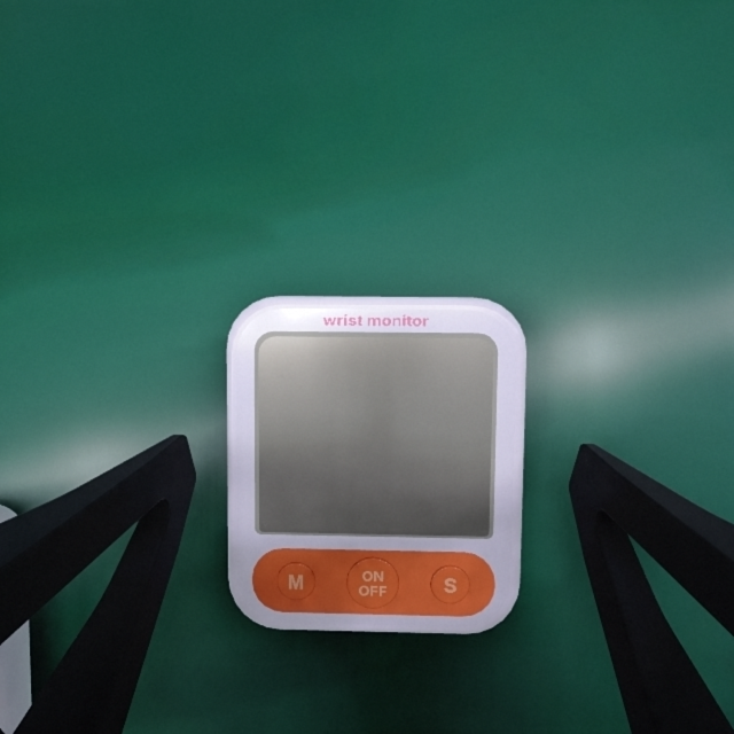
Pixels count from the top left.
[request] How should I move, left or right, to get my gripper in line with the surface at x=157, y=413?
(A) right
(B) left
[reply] (B) left
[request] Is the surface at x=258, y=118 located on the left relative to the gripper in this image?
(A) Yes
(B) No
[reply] (A) Yes
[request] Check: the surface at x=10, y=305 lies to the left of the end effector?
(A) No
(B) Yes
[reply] (B) Yes
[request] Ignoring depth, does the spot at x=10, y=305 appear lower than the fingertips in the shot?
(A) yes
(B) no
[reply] (B) no
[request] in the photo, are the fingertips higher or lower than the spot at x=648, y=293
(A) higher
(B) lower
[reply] (B) lower
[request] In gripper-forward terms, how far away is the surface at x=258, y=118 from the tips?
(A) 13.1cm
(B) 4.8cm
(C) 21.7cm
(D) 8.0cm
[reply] (D) 8.0cm
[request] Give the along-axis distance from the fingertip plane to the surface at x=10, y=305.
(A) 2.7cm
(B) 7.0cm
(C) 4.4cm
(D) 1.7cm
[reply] (C) 4.4cm
